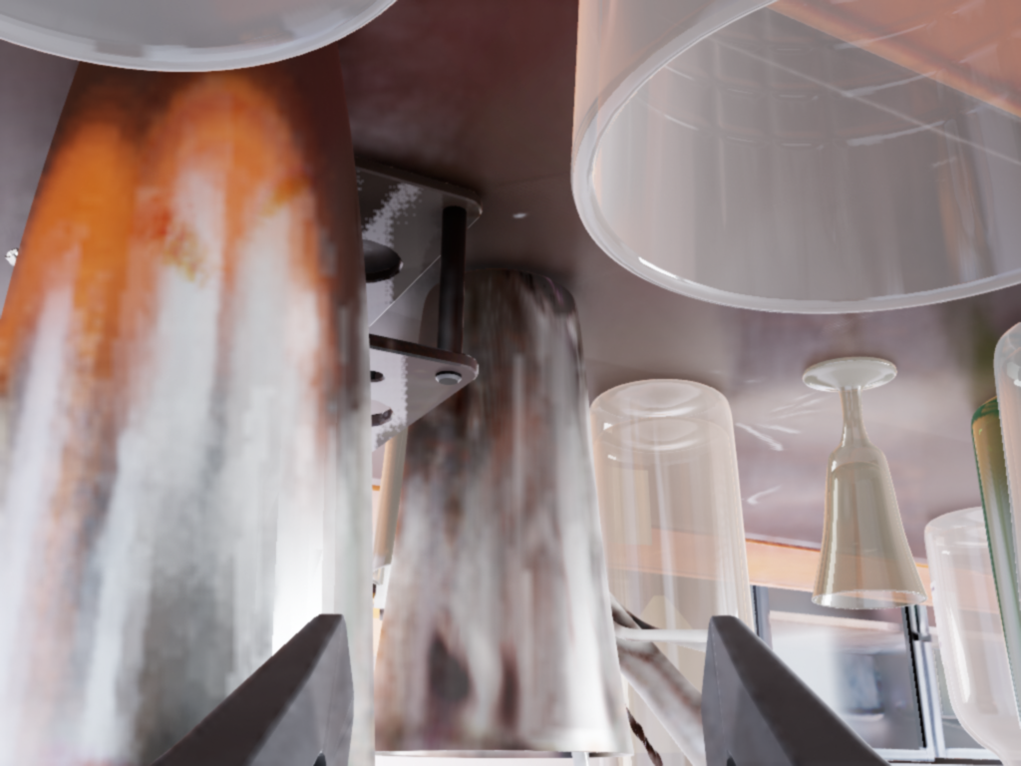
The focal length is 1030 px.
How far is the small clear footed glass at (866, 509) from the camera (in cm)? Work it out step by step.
True size ≈ 11.3 cm
Endpoints: (860, 357), (870, 609)
Size in pixels = √((870 - 860)² + (609 - 357)²) = 252 px
Depth = focal length · true size / size in pixels = 1030 · 11.3 / 252 = 46.2 cm
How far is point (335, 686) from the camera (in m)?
0.108
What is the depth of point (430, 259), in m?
0.366
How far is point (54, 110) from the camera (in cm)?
29.6
